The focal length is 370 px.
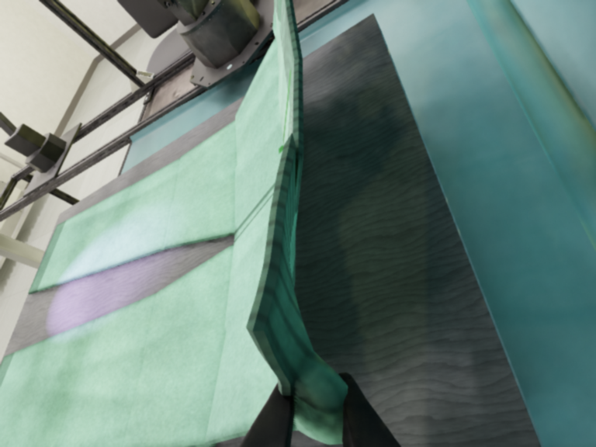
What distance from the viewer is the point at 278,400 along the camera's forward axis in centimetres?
9.9

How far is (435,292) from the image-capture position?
0.634ft

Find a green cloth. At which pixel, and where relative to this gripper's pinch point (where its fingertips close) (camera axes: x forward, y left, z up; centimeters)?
(153, 356), offset (17.0, 11.7, -5.4)

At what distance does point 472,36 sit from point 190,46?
457mm

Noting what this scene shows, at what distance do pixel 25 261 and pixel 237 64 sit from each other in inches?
59.82

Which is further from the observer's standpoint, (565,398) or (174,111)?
(174,111)

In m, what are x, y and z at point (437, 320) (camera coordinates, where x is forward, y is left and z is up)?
(0.186, -0.071, -0.049)

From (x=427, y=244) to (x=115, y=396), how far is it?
0.854ft

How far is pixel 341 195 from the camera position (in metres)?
0.262

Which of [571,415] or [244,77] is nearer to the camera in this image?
[571,415]

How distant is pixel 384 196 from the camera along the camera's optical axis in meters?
0.241

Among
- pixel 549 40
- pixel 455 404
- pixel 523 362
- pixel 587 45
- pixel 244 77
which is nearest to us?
pixel 455 404

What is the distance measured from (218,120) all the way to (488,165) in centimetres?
28.4

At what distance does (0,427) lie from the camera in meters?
0.357

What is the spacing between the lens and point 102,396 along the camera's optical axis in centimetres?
29.4

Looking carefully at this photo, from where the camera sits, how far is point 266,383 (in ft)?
0.548

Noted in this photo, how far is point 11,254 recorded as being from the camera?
5.030 ft

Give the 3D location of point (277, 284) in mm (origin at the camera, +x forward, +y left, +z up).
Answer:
(89, 5, -15)
